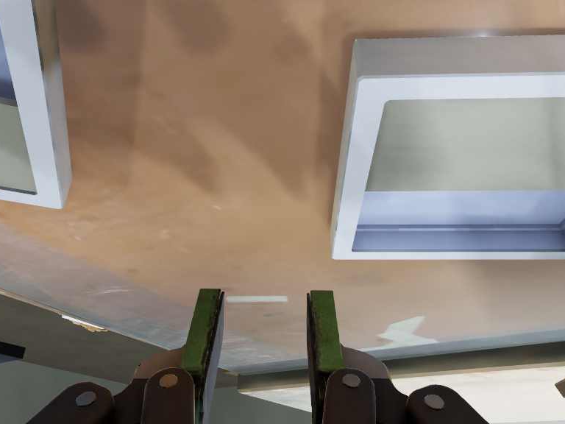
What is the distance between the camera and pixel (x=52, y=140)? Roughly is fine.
15 cm
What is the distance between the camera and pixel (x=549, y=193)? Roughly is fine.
20 cm
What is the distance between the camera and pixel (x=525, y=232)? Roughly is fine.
23 cm
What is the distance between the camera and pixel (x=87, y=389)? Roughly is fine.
11 cm
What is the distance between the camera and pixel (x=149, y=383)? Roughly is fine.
11 cm
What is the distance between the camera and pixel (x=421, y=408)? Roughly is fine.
11 cm
